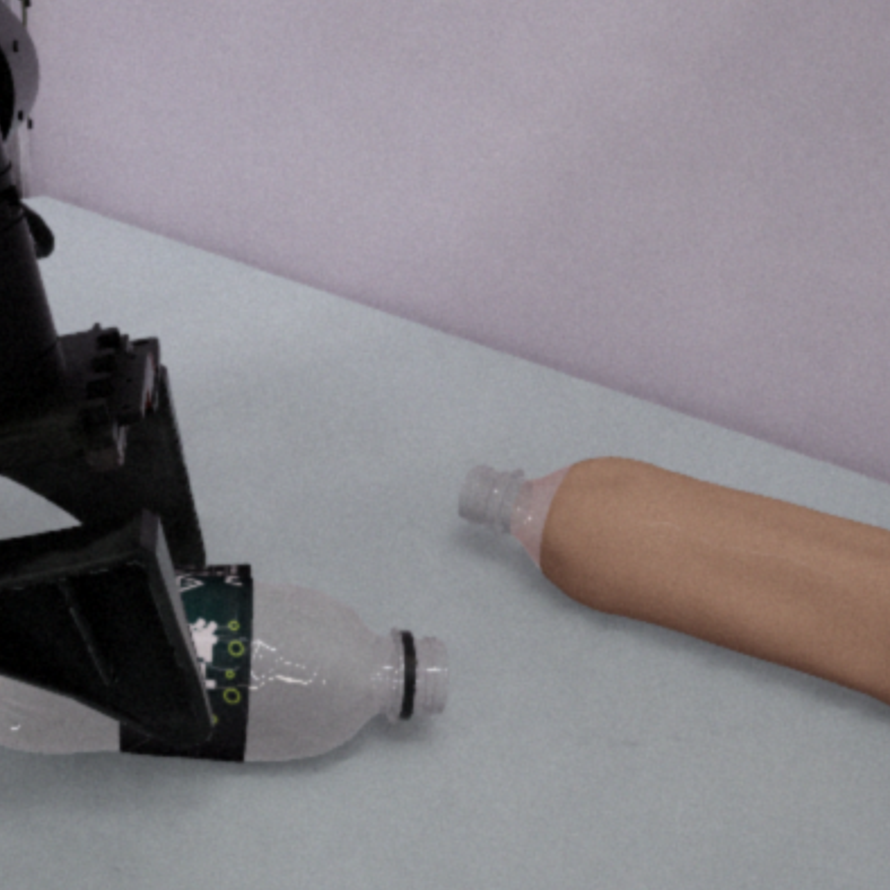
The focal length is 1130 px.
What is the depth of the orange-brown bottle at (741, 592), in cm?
45.6
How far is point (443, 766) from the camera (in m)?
0.388
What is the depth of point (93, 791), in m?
0.364
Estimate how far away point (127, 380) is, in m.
0.332
